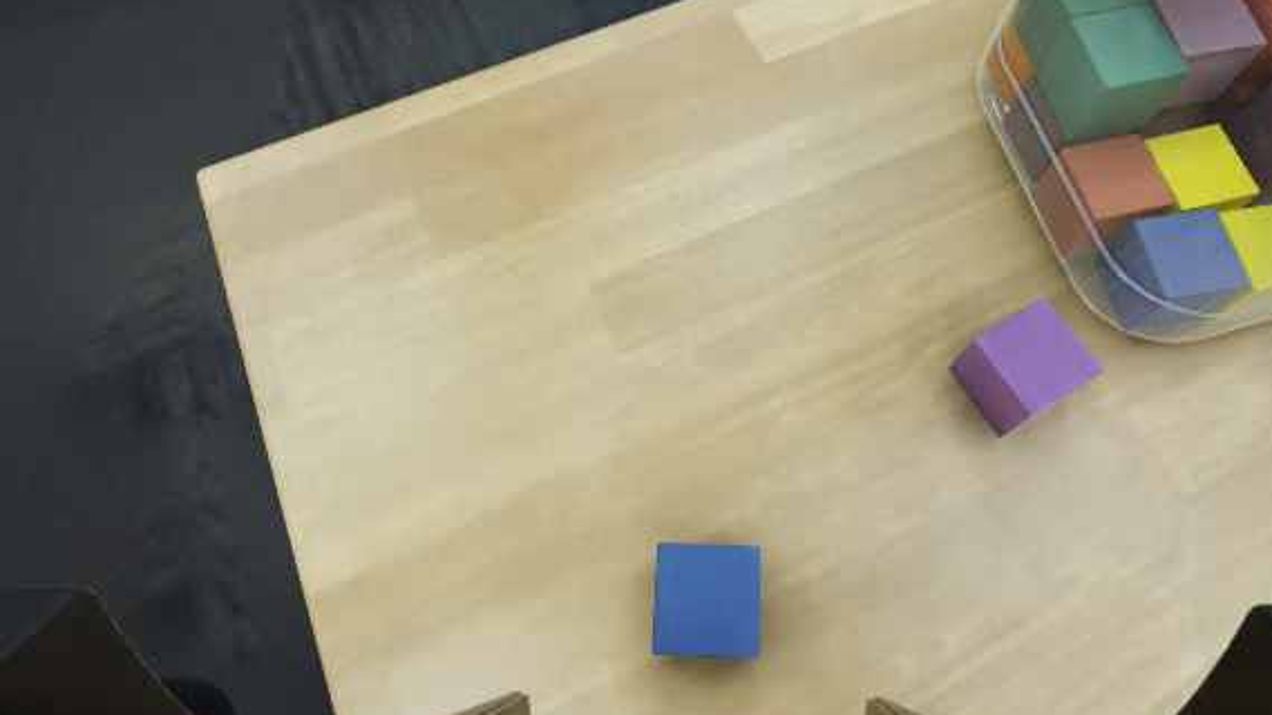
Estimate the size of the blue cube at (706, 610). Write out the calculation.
Actual size ~ 2.5 cm
Edges: (705, 656), (708, 545)
Size in pixels = sqrt((708 - 705)**2 + (656 - 545)**2) = 111 px
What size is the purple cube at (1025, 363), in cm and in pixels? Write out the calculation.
Actual size ~ 3.4 cm
Edges: (972, 402), (1072, 330)
Size in pixels = sqrt((1072 - 972)**2 + (402 - 330)**2) = 123 px
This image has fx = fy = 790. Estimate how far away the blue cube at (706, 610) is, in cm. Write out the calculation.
Depth = focal length * actual size / size in pixels = 790 * 2.5 / 111 = 17.8 cm
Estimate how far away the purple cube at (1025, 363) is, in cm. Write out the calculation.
Depth = focal length * actual size / size in pixels = 790 * 3.4 / 123 = 21.8 cm
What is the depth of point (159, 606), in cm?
89.7
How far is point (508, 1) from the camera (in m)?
1.250
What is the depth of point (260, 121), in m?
1.155
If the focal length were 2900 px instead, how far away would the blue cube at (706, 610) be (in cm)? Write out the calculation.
Depth = focal length * actual size / size in pixels = 2900 * 2.5 / 111 = 65.3 cm
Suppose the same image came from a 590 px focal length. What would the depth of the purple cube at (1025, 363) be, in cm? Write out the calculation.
Depth = focal length * actual size / size in pixels = 590 * 3.4 / 123 = 16.3 cm
